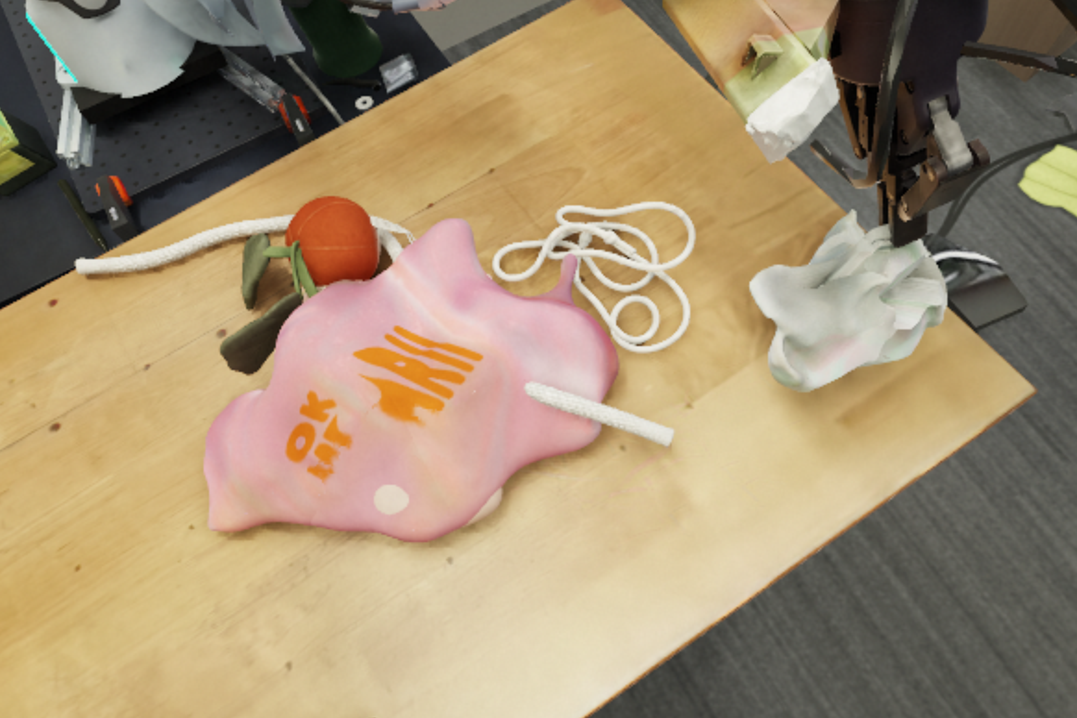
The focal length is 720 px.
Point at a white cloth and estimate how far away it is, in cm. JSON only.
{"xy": [826, 304], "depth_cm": 48.7}
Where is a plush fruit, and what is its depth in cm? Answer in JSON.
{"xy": [343, 232], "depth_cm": 58.2}
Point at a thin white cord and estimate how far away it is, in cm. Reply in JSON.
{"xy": [587, 230], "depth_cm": 61.3}
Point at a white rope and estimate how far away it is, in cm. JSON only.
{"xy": [93, 265], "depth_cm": 66.4}
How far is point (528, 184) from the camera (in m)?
0.676
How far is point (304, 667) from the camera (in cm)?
52.7
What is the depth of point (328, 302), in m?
0.552
